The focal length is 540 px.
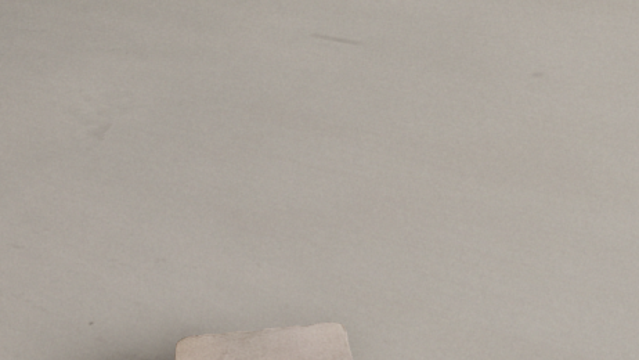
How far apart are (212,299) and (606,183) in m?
0.167

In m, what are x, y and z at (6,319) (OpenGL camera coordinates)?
(-0.106, -0.047, -0.167)

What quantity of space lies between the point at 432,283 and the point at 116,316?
10.8cm

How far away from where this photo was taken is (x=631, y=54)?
327mm

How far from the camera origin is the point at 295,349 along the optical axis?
119mm

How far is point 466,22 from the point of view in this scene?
36.2 centimetres

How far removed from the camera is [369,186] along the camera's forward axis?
9.01 inches

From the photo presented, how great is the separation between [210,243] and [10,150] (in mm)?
122

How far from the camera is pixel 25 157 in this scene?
0.786 ft

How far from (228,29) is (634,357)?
11.19 inches

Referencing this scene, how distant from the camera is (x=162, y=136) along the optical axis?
25.5 centimetres

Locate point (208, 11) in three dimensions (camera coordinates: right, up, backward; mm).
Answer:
(-80, 116, -377)

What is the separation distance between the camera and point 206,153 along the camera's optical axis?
0.804 feet

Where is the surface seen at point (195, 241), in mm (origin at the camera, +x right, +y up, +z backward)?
(-48, -24, -199)

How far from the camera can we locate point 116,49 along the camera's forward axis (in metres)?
0.330

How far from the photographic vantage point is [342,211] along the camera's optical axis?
216 millimetres

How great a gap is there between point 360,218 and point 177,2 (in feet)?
0.848
